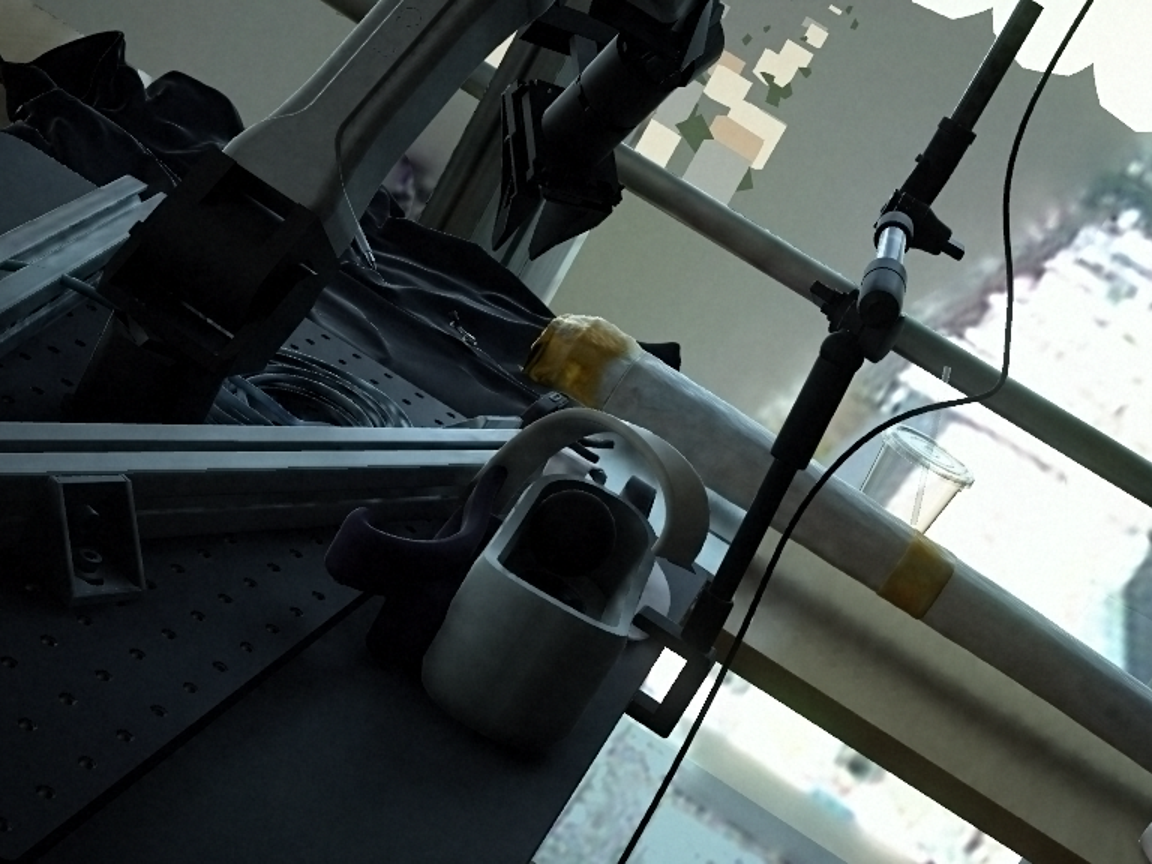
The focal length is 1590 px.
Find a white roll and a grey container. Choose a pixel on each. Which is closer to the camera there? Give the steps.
White roll: at (929, 572), depth ≈ 130.2 cm
Grey container: at (539, 597), depth ≈ 72.3 cm
Compare the depths: 72.3 < 130.2
Closer: grey container
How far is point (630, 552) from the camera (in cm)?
89.3
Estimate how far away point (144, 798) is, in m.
0.579
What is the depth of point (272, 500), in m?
0.788
